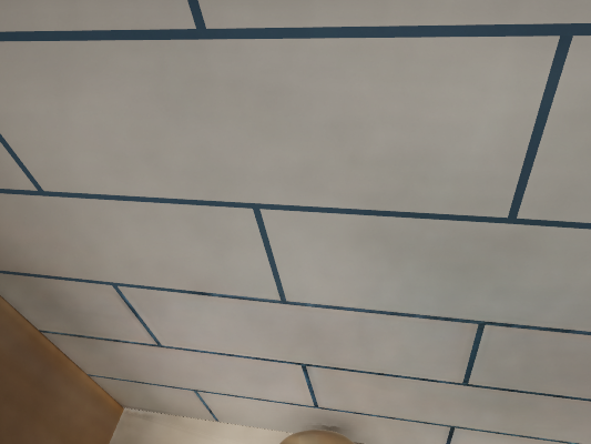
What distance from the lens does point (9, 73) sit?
87 millimetres

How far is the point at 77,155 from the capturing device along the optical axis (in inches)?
3.96

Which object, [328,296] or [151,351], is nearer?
[328,296]

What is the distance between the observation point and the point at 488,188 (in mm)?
84

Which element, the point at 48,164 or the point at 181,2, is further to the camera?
the point at 48,164

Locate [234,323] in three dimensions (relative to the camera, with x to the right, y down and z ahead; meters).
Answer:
(-0.018, 0.029, 0.144)

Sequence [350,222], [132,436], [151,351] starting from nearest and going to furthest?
[350,222], [151,351], [132,436]

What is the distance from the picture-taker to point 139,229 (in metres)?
0.116

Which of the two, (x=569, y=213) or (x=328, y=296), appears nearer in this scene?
(x=569, y=213)

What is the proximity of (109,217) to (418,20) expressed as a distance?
0.267ft

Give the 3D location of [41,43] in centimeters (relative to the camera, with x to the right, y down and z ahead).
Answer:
(-4.0, -2.8, 8.1)

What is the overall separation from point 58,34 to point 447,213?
0.072 meters

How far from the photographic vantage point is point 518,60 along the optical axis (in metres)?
0.066

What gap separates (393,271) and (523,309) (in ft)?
0.103

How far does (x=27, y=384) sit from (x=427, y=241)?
150 millimetres

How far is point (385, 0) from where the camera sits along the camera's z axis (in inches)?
2.50

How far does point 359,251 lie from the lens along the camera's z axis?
0.347 feet

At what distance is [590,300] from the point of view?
10.2cm

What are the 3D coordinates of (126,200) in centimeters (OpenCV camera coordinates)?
(-3.6, -0.5, 10.8)

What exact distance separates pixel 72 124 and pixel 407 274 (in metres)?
0.074

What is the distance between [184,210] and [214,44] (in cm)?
4.2

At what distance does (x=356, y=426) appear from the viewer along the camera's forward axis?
19.4cm

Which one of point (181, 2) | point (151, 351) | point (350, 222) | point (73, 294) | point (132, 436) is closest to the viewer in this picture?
point (181, 2)
